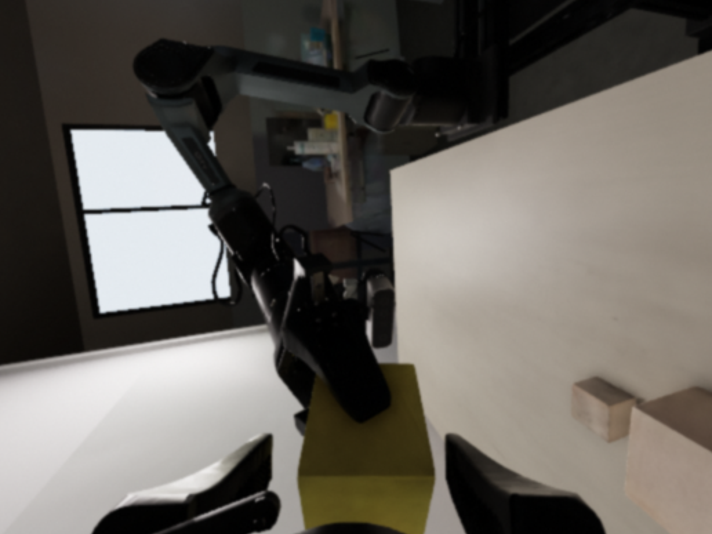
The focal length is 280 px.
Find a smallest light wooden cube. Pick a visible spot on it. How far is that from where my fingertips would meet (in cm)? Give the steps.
Where the fingertips would meet: at (357, 457), depth ≈ 14.2 cm
Smallest light wooden cube: at (610, 406), depth ≈ 28.0 cm
Forward = object depth - fingertip depth = 28.0 - 14.2 = 13.8 cm
Right of the fingertips ≈ 24.7 cm
Down from the fingertips ≈ 5.7 cm
Straight-line distance = sqrt(forward^2 + right^2 + down^2) = sqrt(13.8^2 + 24.7^2 + 5.7^2) = 28.9 cm
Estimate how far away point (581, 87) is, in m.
1.036
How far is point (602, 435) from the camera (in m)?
0.288
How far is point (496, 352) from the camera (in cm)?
48.9
